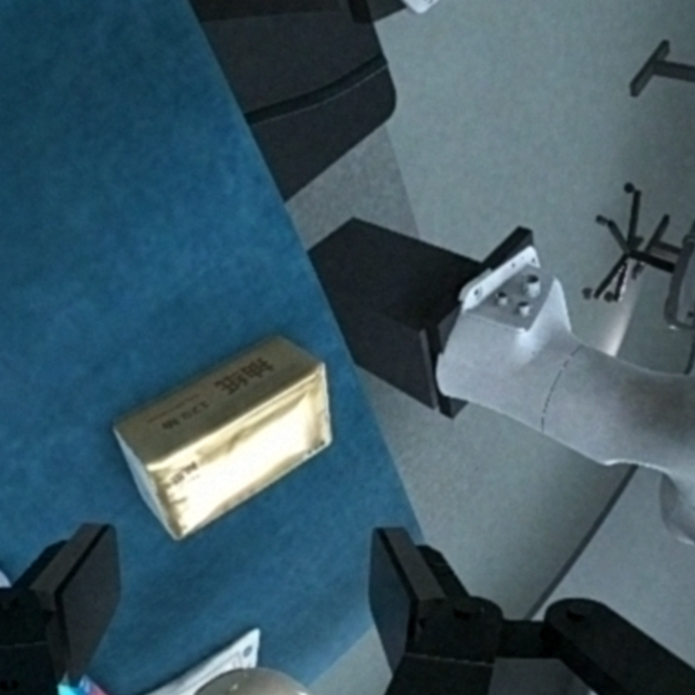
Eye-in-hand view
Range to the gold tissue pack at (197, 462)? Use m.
Around 0.395 meters.
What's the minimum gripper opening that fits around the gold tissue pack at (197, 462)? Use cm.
The gold tissue pack at (197, 462): about 10.5 centimeters.
